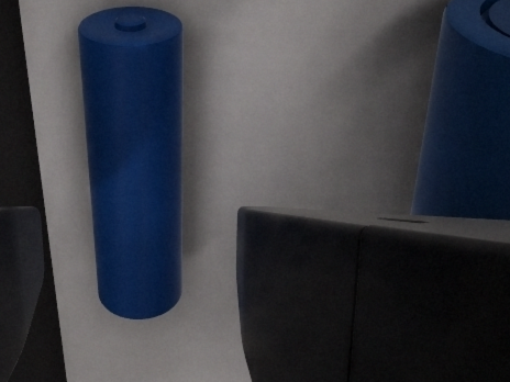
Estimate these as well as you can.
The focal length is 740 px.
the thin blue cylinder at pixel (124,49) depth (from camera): 98mm.
